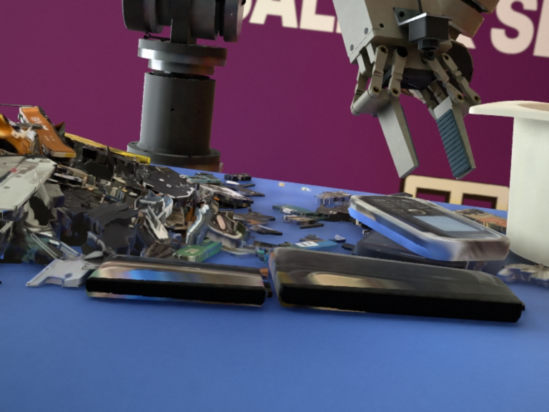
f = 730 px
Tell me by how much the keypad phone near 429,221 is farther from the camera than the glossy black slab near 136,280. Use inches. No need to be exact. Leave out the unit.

5

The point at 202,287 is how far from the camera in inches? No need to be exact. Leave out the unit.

14

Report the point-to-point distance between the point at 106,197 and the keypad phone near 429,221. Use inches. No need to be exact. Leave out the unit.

8

